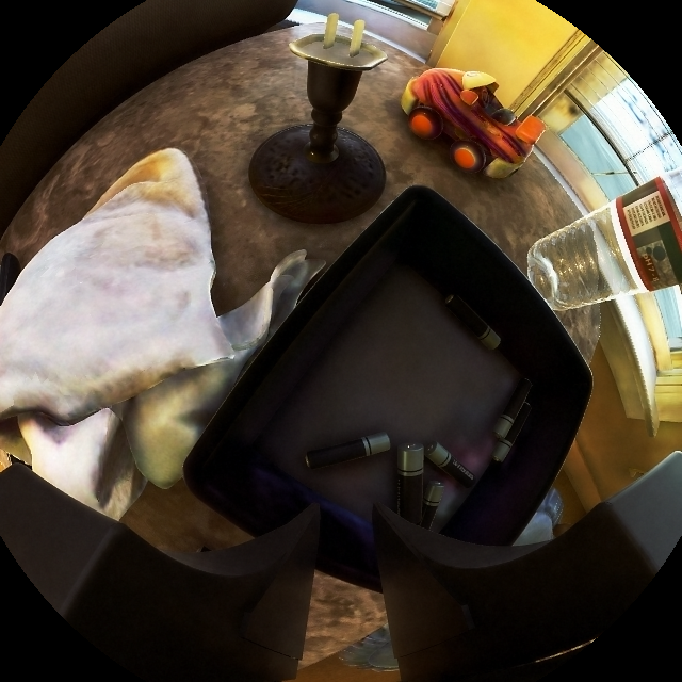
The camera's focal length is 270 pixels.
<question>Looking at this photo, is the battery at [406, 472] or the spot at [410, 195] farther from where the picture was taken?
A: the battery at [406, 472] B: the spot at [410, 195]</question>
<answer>A</answer>
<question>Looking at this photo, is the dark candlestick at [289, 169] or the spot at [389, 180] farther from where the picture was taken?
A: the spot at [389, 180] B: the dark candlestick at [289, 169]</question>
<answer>A</answer>
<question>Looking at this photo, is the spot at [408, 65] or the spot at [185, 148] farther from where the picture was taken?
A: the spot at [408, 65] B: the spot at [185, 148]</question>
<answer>A</answer>
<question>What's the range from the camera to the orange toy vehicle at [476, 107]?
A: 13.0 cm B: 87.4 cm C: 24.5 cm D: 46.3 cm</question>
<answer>A</answer>
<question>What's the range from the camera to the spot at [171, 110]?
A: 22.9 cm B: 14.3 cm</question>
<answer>B</answer>
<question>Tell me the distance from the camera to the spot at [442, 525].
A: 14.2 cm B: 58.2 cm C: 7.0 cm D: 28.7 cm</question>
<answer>A</answer>
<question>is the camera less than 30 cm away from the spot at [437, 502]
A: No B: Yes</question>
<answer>B</answer>
